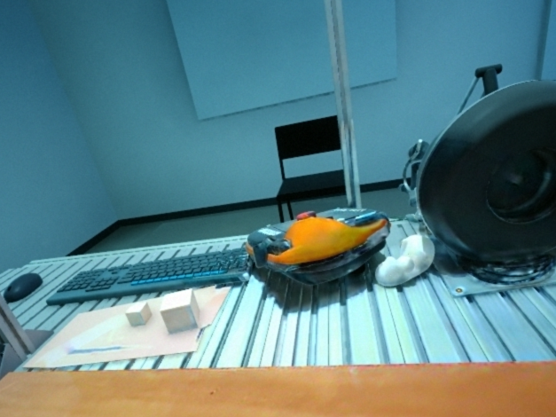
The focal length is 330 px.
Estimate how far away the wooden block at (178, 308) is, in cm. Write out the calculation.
True span ≈ 6.6 cm
Endpoints: (175, 292), (184, 330)
Apparent span = √((184 − 175)² + (330 − 292)²) = 39 px
Distance from the camera = focal length × true span ÷ apparent span = 330 × 6.6 ÷ 39 = 55.8 cm
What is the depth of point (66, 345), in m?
0.569
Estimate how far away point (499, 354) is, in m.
0.380
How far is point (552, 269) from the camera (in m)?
0.486
